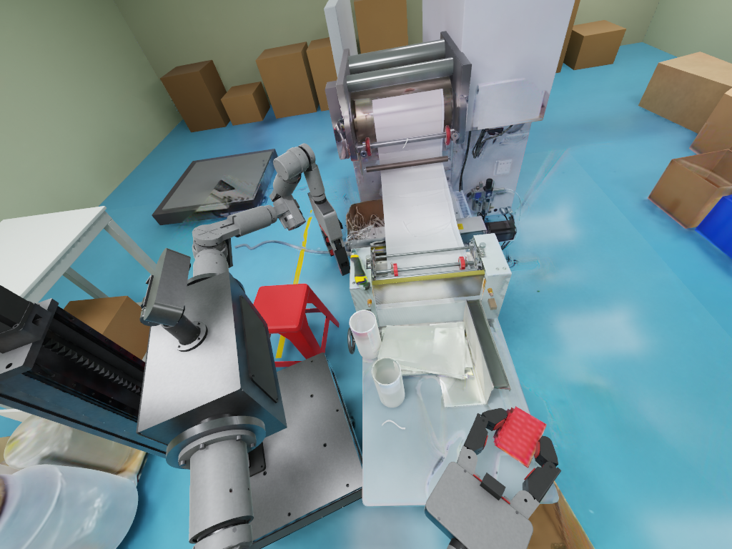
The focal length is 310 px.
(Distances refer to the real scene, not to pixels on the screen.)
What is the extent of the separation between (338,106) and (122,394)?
3.822 feet

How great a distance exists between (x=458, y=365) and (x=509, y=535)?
462 mm

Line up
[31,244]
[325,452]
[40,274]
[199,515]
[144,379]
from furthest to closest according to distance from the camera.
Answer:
1. [31,244]
2. [40,274]
3. [325,452]
4. [144,379]
5. [199,515]

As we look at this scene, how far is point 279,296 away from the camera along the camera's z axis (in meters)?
1.500

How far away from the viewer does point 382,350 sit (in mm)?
1061

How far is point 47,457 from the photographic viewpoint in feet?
3.777

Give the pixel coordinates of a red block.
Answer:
[515,440]

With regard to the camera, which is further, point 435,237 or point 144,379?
point 435,237

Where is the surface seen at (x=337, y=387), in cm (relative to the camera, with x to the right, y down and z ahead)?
(-12.4, 49.5, 135.1)

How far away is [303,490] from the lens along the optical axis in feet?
3.286

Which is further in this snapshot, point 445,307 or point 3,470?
point 3,470

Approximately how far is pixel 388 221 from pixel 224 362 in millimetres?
897

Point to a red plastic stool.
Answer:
(293,324)

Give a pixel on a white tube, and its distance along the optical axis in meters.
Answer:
(367, 328), 1.092 meters

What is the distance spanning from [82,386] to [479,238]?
107.2 centimetres

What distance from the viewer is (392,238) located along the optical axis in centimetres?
122.9

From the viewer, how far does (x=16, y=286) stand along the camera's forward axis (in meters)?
1.160

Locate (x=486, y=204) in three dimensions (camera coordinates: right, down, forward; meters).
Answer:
(0.773, -0.452, 1.972)

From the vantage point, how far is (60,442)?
1.176 m

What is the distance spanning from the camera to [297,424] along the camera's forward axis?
1.141m
